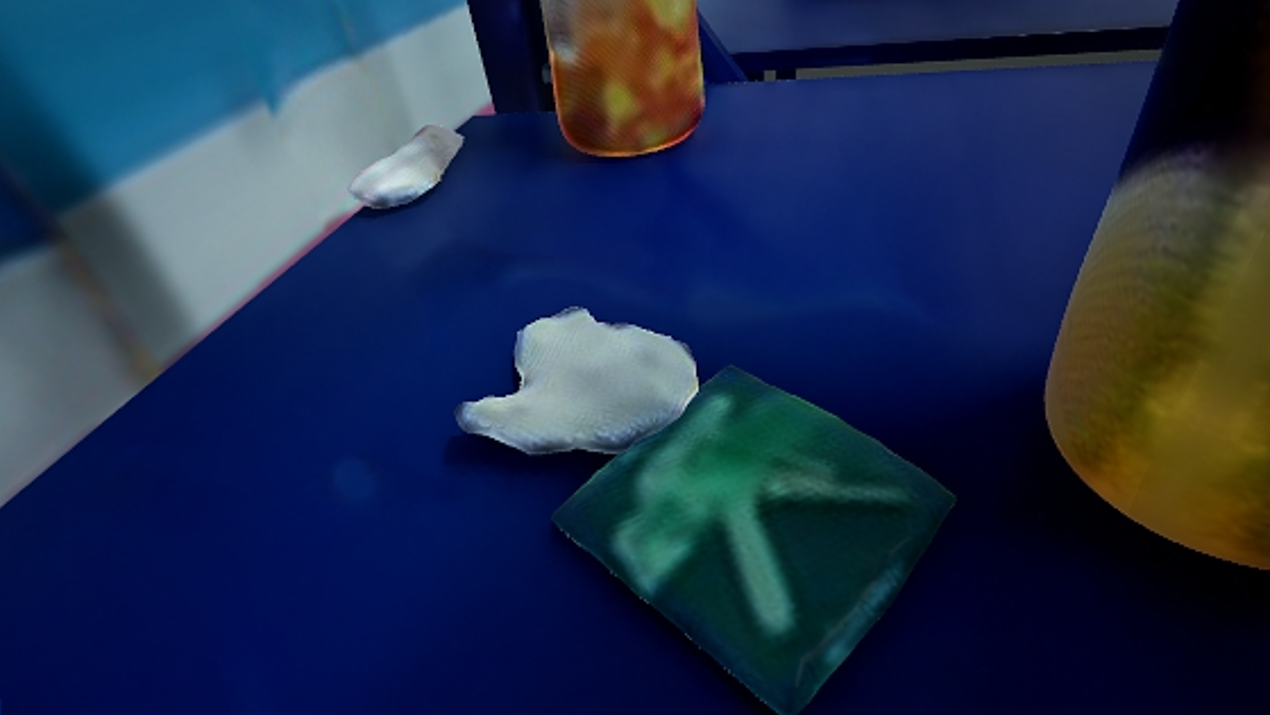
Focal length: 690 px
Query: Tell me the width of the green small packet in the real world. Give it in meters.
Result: 0.053 m
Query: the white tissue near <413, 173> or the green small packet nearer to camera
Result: the green small packet
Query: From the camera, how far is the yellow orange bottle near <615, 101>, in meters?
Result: 0.259 m
